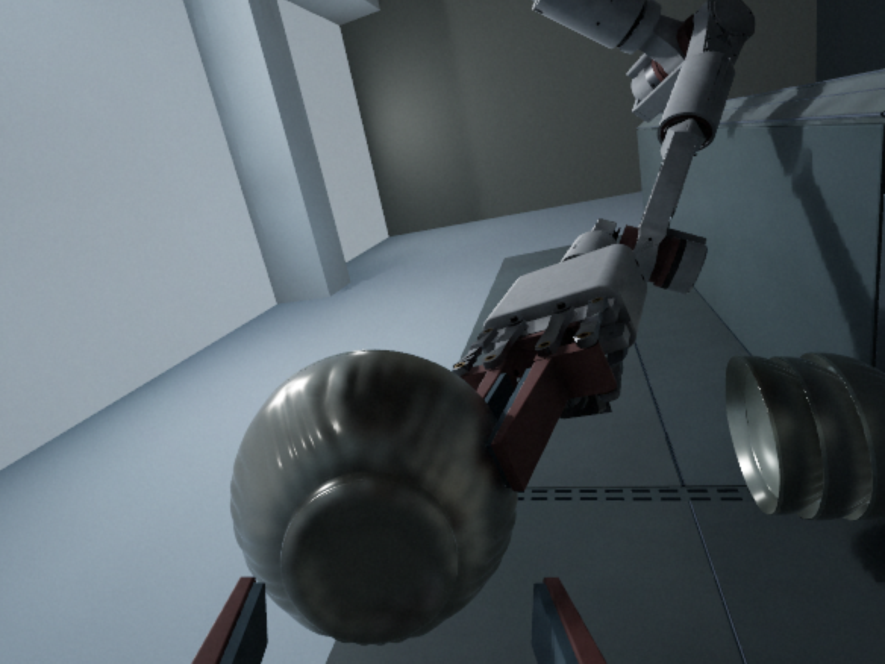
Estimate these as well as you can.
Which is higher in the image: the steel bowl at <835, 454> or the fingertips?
The steel bowl at <835, 454>.
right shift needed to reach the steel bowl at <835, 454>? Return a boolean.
True
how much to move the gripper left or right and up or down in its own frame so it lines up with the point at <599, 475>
215 mm to the right, 153 mm down.
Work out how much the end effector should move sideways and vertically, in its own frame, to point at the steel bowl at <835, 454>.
274 mm to the right, 32 mm down.
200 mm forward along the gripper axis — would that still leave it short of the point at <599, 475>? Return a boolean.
True
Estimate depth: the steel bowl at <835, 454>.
Around 292 mm.
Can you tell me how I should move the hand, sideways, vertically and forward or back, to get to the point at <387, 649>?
10 mm to the left, 231 mm down, 209 mm forward.
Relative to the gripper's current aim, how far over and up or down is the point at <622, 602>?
174 mm to the right, 181 mm down.
